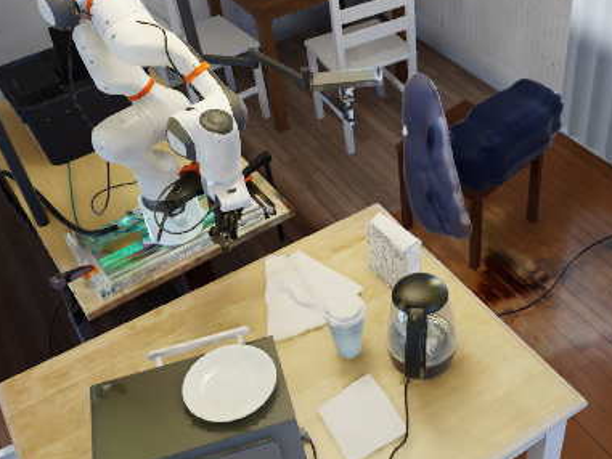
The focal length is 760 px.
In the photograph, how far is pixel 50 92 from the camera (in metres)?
2.33

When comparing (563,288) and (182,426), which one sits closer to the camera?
(182,426)

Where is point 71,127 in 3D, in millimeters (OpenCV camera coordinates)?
(-714, -314, 2411)

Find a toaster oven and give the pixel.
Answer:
[199,458]

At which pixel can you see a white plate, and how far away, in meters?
[219, 377], 1.452 meters

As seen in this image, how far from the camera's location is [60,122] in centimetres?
237.9

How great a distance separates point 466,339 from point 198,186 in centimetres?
68.2

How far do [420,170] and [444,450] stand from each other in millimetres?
1122

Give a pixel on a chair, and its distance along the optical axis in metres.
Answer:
(431, 191), 2.436 metres

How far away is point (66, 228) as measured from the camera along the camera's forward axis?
2243 millimetres

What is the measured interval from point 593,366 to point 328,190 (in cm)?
146.9

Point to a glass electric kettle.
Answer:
(413, 326)

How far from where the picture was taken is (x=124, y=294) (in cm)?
201.6

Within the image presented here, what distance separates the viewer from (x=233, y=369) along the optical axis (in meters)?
1.46

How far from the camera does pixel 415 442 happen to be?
1526 millimetres

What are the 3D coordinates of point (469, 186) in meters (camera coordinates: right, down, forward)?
(0.598, -0.156, 2.741)

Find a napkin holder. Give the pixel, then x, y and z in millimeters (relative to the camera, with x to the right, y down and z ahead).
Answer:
(402, 236), at (219, 16, 1717)

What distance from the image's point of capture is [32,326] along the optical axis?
3190 mm

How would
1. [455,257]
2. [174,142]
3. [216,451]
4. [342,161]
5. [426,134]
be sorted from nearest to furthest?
[216,451], [174,142], [426,134], [455,257], [342,161]

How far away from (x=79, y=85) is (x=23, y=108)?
179mm

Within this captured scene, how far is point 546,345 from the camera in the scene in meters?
2.75

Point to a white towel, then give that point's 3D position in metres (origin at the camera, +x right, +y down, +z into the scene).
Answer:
[302, 286], at (-0.006, 0.139, 1.877)

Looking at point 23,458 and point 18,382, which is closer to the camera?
point 23,458
